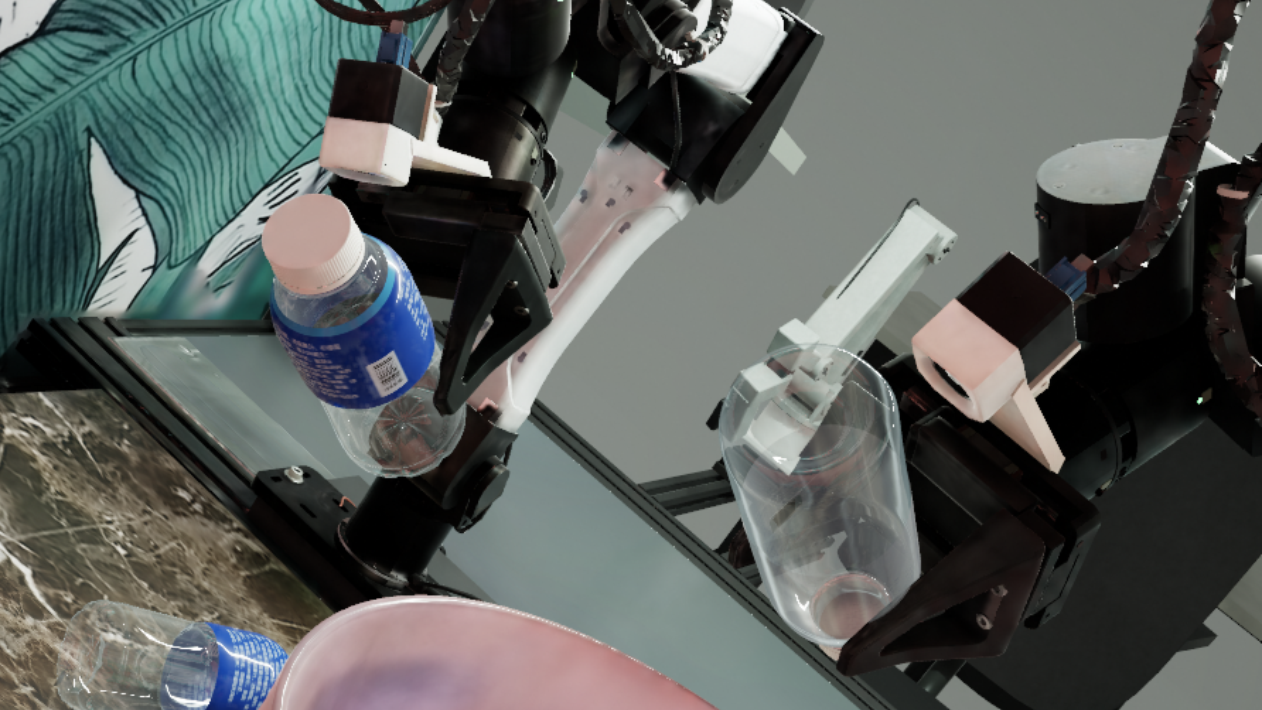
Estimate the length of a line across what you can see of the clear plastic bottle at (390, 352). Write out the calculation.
Real size: about 5.8 cm
Opposite edges: (312, 393), (434, 330)
Apparent size = sqrt((434 - 312)^2 + (393 - 330)^2) = 137 px
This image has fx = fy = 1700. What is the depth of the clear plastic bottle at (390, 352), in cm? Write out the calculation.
Distance = focal length * real size / apparent size = 1700 * 5.8 / 137 = 72.0 cm
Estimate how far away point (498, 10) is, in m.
0.738
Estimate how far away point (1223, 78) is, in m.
0.537
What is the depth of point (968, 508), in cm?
62.7
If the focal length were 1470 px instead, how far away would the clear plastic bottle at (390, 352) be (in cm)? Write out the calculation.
Distance = focal length * real size / apparent size = 1470 * 5.8 / 137 = 62.2 cm
